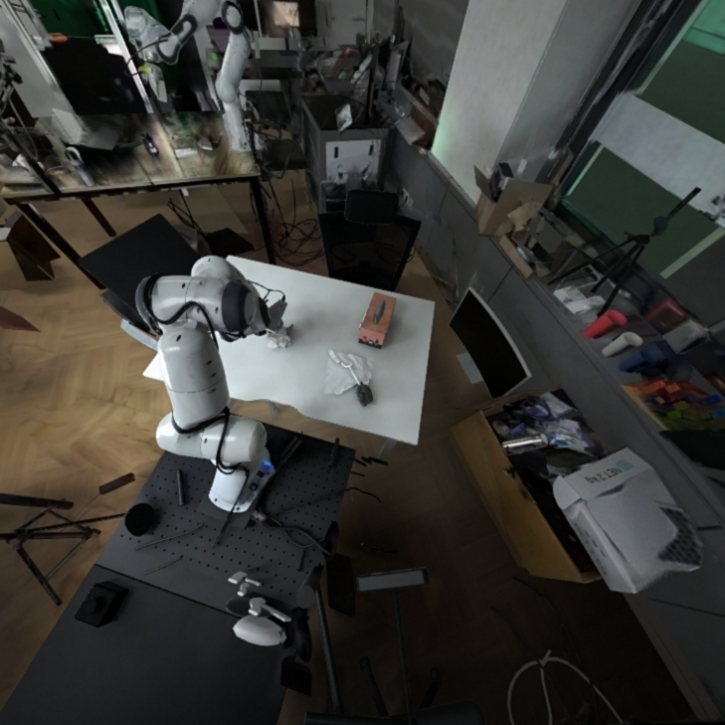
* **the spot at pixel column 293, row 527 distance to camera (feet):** 3.0
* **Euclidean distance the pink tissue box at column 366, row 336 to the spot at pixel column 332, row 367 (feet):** 0.7
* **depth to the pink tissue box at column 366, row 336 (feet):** 4.3
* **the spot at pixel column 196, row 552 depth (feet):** 2.9
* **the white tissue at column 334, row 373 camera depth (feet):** 4.2
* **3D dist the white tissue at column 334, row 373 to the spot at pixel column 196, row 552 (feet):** 2.6
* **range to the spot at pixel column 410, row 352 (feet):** 4.5
